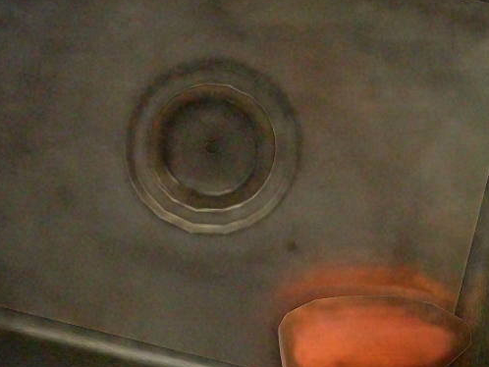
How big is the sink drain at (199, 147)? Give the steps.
Actual size: about 8.5 cm
Edge pixels: (148, 147), (275, 147)
Size in the image = 275 - 148 = 127 px
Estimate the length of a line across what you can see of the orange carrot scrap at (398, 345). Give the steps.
Actual size: about 11.7 cm
Edge pixels: (279, 345), (469, 345)
Size in the image = 469 - 279 = 190 px
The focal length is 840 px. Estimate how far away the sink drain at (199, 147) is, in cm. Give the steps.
Distance = focal length * actual size / size in the image = 840 * 8.5 / 127 = 56.2 cm
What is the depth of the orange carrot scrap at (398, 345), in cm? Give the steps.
Distance = focal length * actual size / size in the image = 840 * 11.7 / 190 = 51.7 cm
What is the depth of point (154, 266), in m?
0.543
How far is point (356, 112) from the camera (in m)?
0.553
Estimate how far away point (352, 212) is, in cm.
55.0
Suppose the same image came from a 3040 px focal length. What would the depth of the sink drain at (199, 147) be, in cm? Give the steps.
Distance = focal length * actual size / size in the image = 3040 * 8.5 / 127 = 203.5 cm
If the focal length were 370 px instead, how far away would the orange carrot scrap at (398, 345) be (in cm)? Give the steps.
Distance = focal length * actual size / size in the image = 370 * 11.7 / 190 = 22.8 cm
